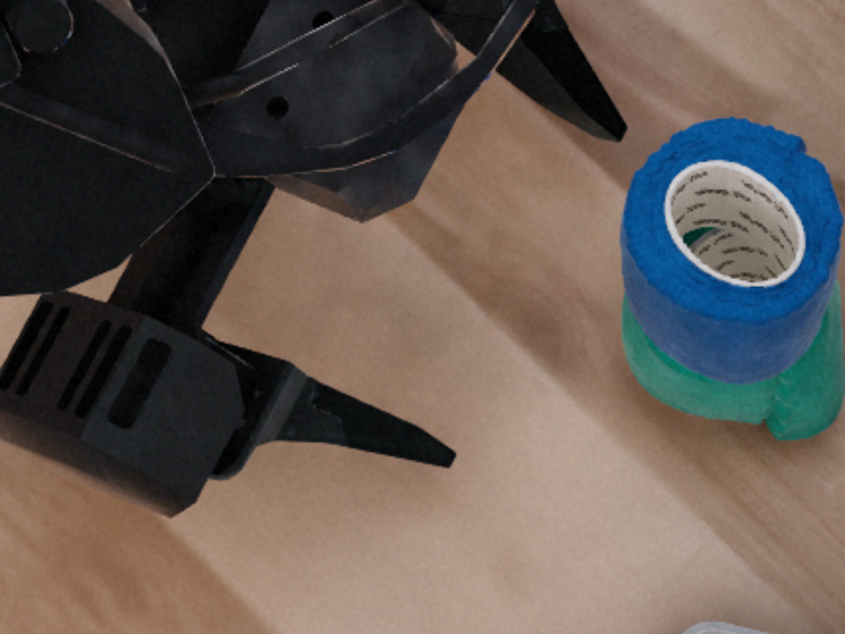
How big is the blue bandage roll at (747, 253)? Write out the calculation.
True size ≈ 4.7 cm
Edge pixels: (619, 221), (836, 276)
Size in pixels = √((836 − 619)² + (276 − 221)²) = 224 px
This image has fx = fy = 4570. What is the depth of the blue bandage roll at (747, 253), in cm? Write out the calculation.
Distance from the camera = focal length × true size ÷ size in pixels = 4570 × 4.7 ÷ 224 = 95.9 cm
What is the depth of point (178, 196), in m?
0.868
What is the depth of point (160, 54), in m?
0.852
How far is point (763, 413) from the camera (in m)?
1.037
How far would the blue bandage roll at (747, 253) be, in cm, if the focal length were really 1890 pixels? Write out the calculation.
Distance from the camera = focal length × true size ÷ size in pixels = 1890 × 4.7 ÷ 224 = 39.7 cm
